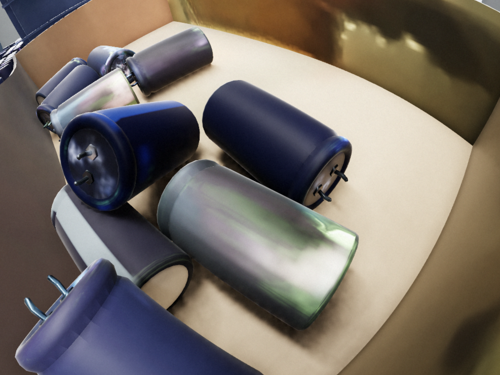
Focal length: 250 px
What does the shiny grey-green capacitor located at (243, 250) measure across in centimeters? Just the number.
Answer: 3.2
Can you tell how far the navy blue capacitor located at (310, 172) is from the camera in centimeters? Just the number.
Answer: 7.6
